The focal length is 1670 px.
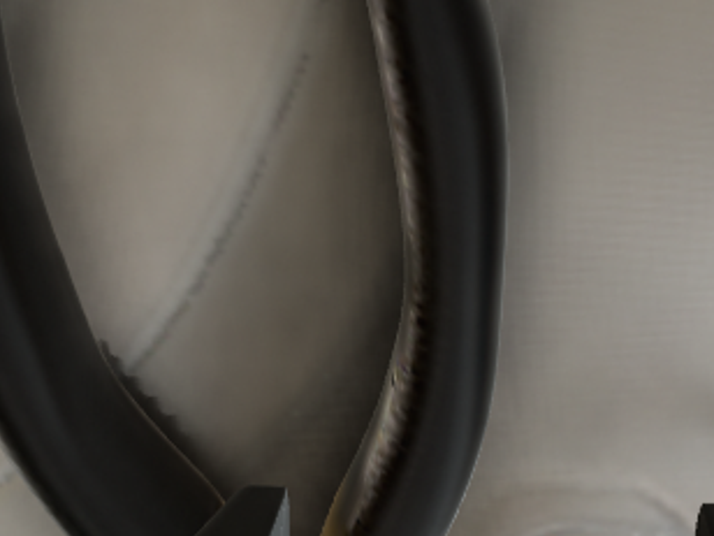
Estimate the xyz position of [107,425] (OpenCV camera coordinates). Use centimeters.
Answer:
(-2.2, 1.4, 15.6)

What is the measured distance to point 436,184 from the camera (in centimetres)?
13.3

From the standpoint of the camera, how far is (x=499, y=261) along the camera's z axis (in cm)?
14.0

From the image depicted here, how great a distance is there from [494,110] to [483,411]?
3.0 centimetres

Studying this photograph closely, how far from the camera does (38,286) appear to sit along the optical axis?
0.15m

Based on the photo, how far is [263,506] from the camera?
10.8 centimetres

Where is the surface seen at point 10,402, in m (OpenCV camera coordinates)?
(-0.030, 0.011, 0.149)

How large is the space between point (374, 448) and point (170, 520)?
0.02 meters

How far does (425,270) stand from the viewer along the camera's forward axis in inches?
5.42

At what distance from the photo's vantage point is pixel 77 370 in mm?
152

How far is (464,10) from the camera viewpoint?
0.412ft

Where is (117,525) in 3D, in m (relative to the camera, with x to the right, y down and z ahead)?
(-0.022, 0.023, 0.157)

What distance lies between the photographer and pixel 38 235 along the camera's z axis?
0.15 metres

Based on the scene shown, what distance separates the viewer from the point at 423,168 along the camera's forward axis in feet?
0.43
